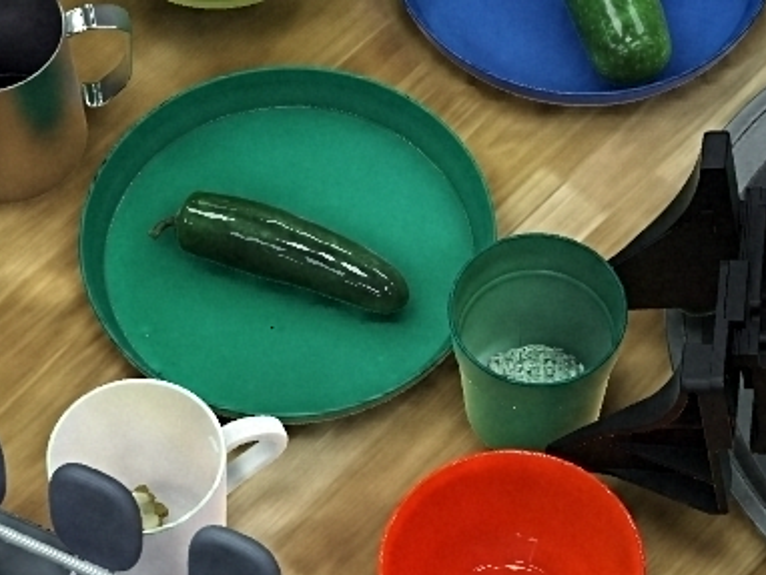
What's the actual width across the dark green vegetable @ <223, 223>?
3 cm
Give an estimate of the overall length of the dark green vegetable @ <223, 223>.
11 cm
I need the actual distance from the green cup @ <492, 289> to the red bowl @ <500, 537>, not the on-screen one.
11 cm
